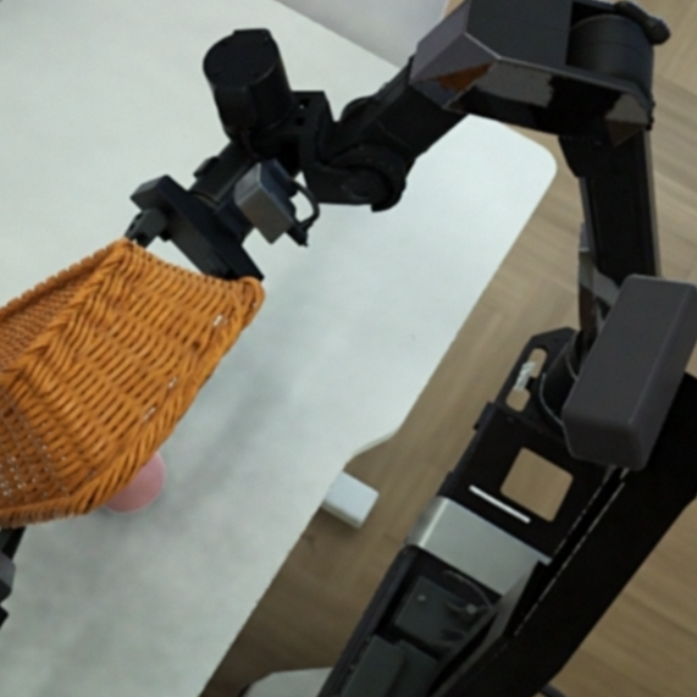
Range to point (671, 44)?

~2.616 metres

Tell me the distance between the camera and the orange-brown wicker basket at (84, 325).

~0.757 metres

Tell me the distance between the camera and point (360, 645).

~1.059 metres

